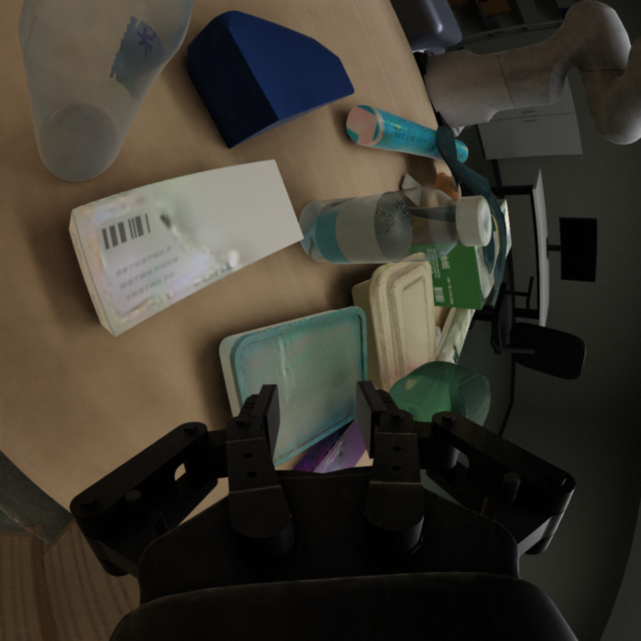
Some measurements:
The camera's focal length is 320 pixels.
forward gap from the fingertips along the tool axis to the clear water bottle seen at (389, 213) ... 7.0 centimetres.
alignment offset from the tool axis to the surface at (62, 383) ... Left 15.7 centimetres and up 0.2 centimetres.
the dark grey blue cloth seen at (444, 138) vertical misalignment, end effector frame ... Up 25.2 centimetres.
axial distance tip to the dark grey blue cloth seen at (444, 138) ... 26.8 centimetres.
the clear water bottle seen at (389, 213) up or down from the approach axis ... Up.
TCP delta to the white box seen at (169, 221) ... Left 7.4 centimetres, up 9.0 centimetres and forward 1.1 centimetres.
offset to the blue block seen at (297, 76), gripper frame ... Left 1.3 centimetres, up 20.1 centimetres and forward 6.2 centimetres.
